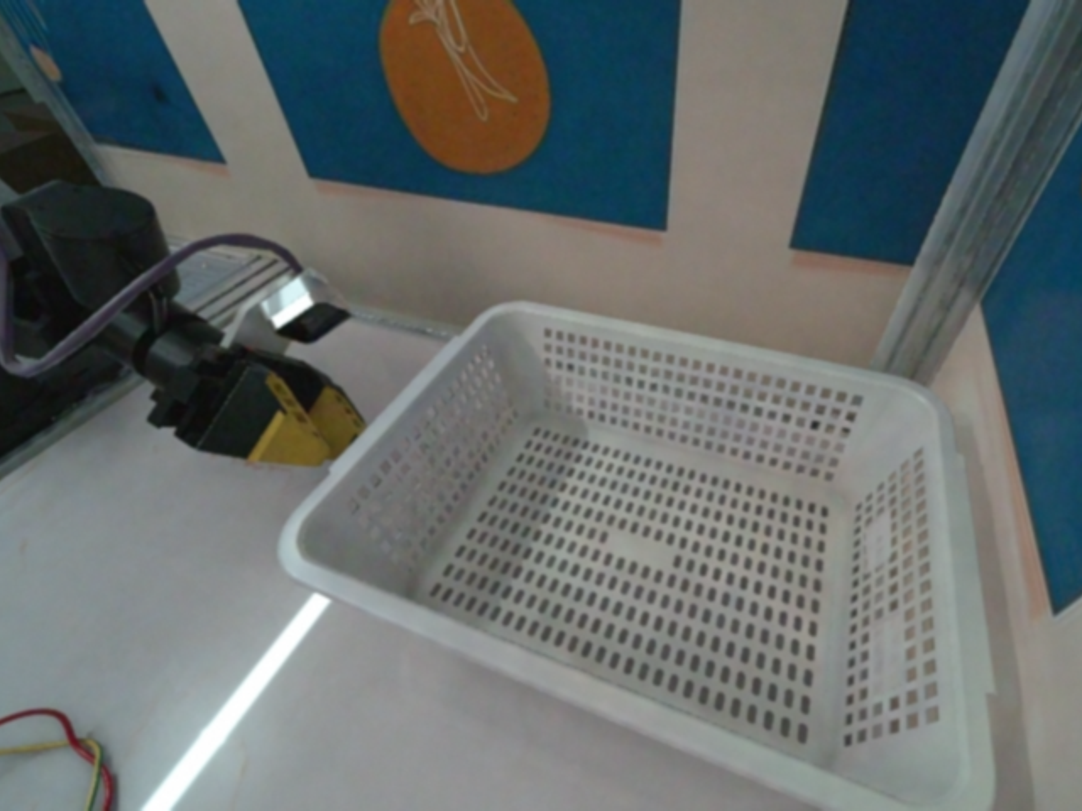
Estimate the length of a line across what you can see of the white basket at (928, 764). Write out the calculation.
Physical span ≈ 35.6 cm
Edge pixels: (395, 397), (990, 647)
Apparent span = √((990 − 395)² + (647 − 397)²) = 645 px
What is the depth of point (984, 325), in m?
0.369
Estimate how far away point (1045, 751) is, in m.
0.208
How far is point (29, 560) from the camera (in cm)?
39.3
